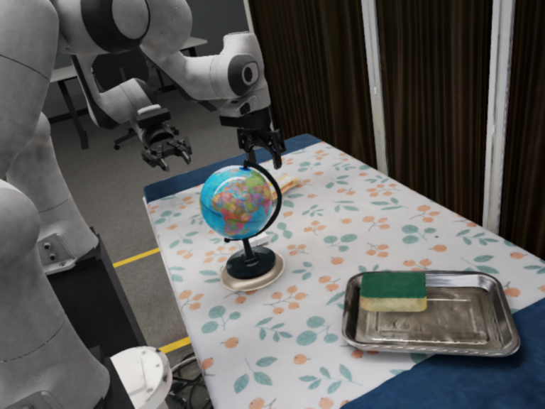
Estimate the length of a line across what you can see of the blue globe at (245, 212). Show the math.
Actual span ≈ 22.6 cm
Edges: (225, 167), (271, 268)
Span in the image = √((271 - 225)² + (268 - 167)²) = 111 px
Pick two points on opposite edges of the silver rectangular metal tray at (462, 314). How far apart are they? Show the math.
Actual span ≈ 25.3 cm
Edges: (343, 307), (512, 315)
Span in the image = √((512 - 343)² + (315 - 307)²) = 169 px
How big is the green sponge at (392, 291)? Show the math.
Actual span ≈ 10.6 cm
Edges: (360, 291), (426, 291)
Span in the image = 426 - 360 = 66 px
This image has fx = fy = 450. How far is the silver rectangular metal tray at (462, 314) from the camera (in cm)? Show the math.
Depth = focal length · actual span / span in the image = 450 · 25.3 / 169 = 67.4 cm
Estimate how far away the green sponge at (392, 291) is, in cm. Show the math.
Depth = focal length · actual span / span in the image = 450 · 10.6 / 66 = 72.3 cm
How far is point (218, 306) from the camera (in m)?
0.849
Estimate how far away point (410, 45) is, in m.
1.206
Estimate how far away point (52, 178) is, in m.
1.013
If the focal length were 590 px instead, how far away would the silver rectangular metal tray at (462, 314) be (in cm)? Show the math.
Depth = focal length · actual span / span in the image = 590 · 25.3 / 169 = 88.3 cm
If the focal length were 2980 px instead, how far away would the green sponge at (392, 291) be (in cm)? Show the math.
Depth = focal length · actual span / span in the image = 2980 · 10.6 / 66 = 478.6 cm
